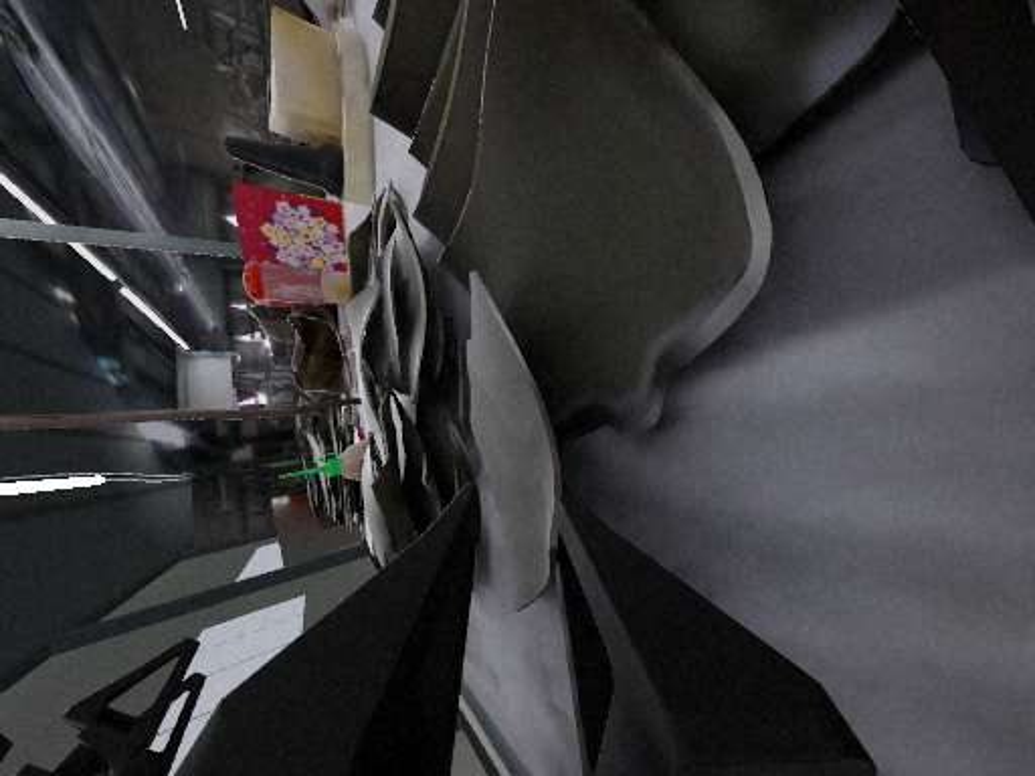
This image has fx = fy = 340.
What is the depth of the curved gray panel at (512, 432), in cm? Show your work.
Physical size ≈ 12.5 cm
Endpoints: (475, 270), (548, 587)
Size in the image = sqrt((548 - 475)^2 + (587 - 270)^2) = 325 px
Distance from the camera = focal length * physical size / size in the image = 340 * 12.5 / 325 = 13.1 cm
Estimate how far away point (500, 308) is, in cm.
17.7
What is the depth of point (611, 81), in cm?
9.3
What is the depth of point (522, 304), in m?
0.16
